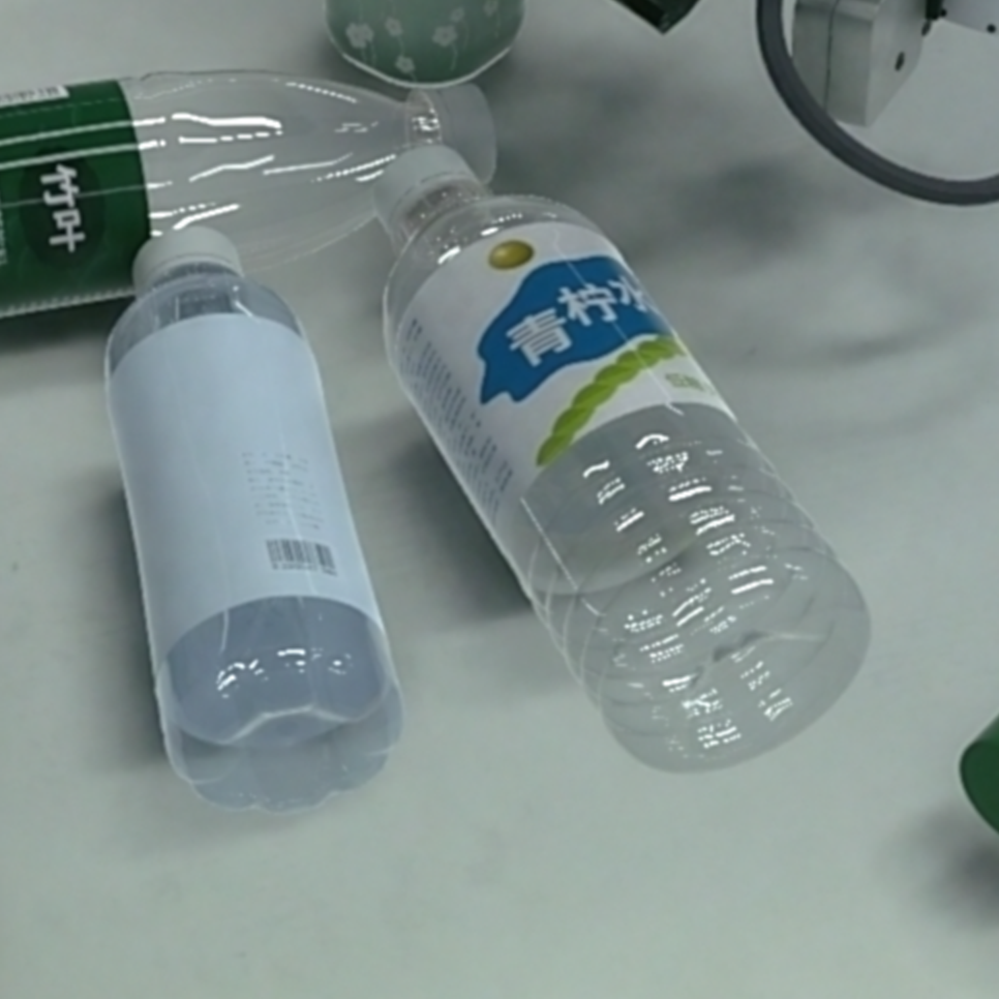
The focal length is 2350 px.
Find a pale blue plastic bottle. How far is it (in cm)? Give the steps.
Position in the image: (291, 723)
Edge pixels: (139, 560), (348, 506)
Apparent size = sqrt((348 - 139)^2 + (560 - 506)^2) = 216 px
Actual size ≈ 5.4 cm
Distance = focal length * actual size / apparent size = 2350 * 5.4 / 216 = 58.8 cm
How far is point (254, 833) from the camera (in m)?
0.57
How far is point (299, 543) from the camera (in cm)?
56.1
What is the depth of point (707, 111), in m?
0.76
